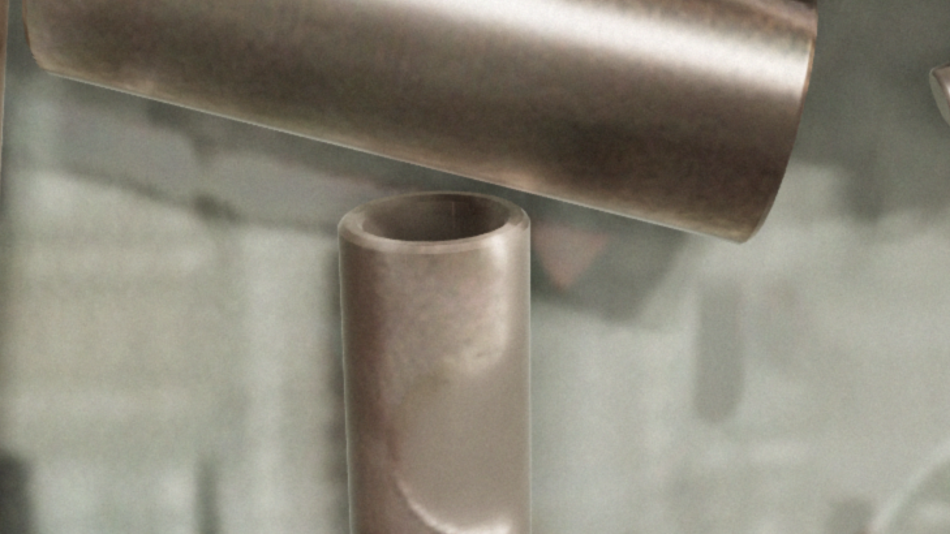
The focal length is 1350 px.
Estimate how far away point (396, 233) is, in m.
0.206
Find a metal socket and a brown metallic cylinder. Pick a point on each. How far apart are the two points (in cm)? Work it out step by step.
Metal socket: pixel (412, 318), depth ≈ 18.6 cm
Brown metallic cylinder: pixel (640, 43), depth ≈ 17.2 cm
Gap in the image plane ≈ 4.8 cm
Depth gap = 18.6 - 17.2 = 1.4 cm
Straight-line distance = √(gap in the image plane² + depth gap²) = √(4.8² + 1.4²) = 5.0 cm
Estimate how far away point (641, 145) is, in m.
0.174
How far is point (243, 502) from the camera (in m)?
0.226
